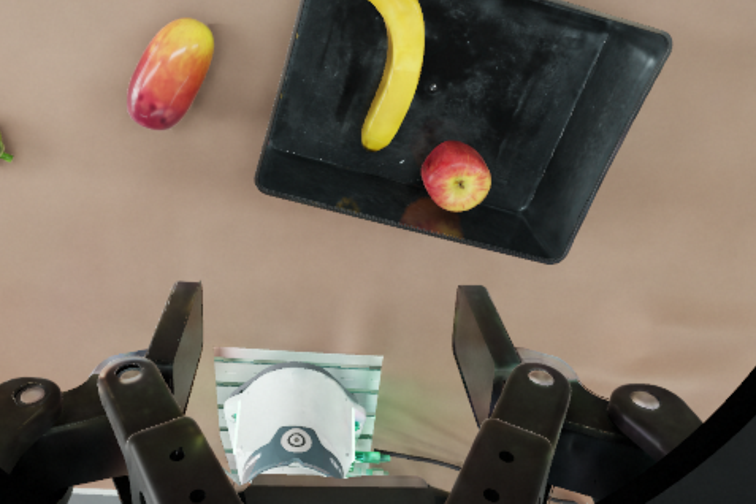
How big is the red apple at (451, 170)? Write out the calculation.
True span ≈ 7.3 cm
Endpoints: (434, 147), (476, 204)
Span in the image = √((476 - 434)² + (204 - 147)²) = 71 px
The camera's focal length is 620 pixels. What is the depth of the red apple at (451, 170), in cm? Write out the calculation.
Depth = focal length · true span / span in the image = 620 · 7.3 / 71 = 63.7 cm
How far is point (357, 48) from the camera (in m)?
0.647
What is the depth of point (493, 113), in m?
0.674
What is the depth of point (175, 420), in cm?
10.9
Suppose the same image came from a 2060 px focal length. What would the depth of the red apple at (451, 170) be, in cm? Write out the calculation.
Depth = focal length · true span / span in the image = 2060 · 7.3 / 71 = 211.8 cm
